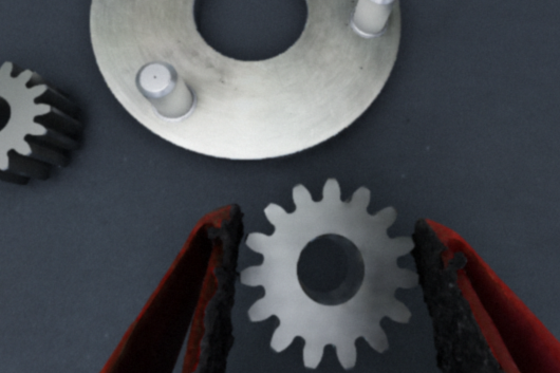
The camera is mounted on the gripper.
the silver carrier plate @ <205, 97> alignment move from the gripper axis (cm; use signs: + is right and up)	[-4.7, 1.1]
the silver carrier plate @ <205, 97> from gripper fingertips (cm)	8.9
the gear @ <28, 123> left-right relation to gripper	left
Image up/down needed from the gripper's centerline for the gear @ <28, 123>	up
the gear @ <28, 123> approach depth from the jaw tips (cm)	4.9
